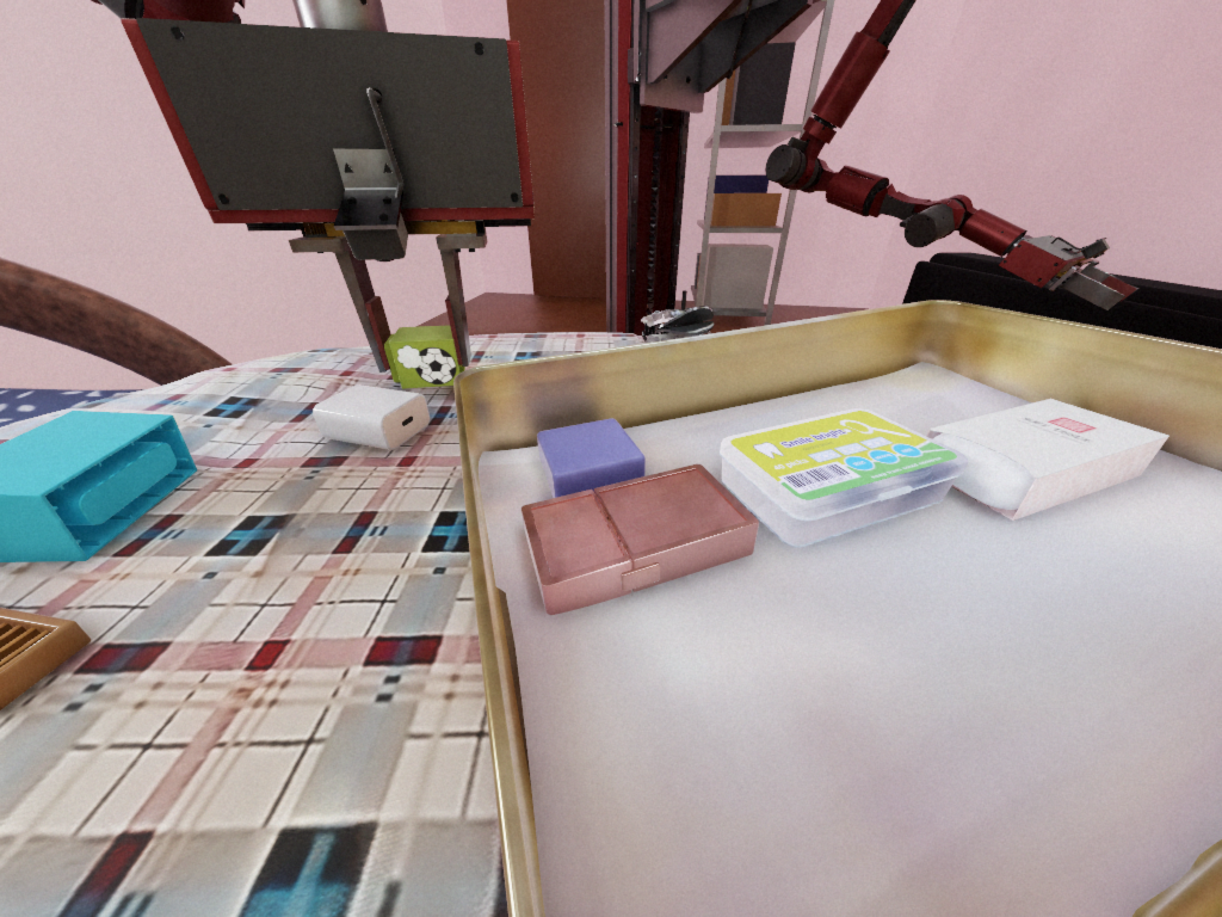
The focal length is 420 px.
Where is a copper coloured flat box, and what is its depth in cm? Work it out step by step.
Position in the image: (629, 553)
Edges: (532, 561), (745, 508)
Size in pixels = sqrt((745 - 532)^2 + (561 - 508)^2) = 219 px
Real size ≈ 7.5 cm
Distance from the camera = focal length * real size / size in pixels = 420 * 7.5 / 219 = 14.4 cm
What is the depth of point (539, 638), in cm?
12.0
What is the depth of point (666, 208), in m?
0.873
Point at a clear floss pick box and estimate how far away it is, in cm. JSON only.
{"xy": [841, 469], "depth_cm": 15.4}
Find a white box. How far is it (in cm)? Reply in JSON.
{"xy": [1075, 461], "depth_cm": 15.5}
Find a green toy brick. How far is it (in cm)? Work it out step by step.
Position in the image: (420, 368)
Edges: (387, 359), (456, 354)
Size in pixels = sqrt((456 - 387)^2 + (359 - 354)^2) = 69 px
Real size ≈ 4.3 cm
Distance from the camera = focal length * real size / size in pixels = 420 * 4.3 / 69 = 26.2 cm
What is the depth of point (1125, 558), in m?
0.139
